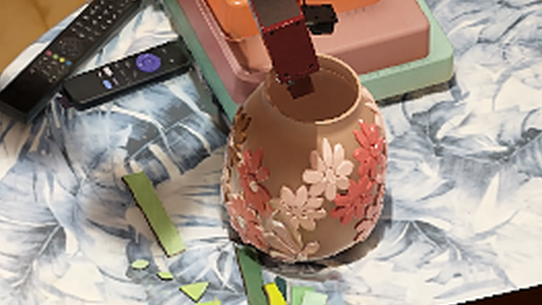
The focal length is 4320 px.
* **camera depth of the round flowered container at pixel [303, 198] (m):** 4.30
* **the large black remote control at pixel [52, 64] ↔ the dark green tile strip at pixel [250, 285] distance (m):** 0.35
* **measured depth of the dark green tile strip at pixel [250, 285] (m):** 4.36
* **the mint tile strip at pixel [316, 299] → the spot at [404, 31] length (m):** 0.32
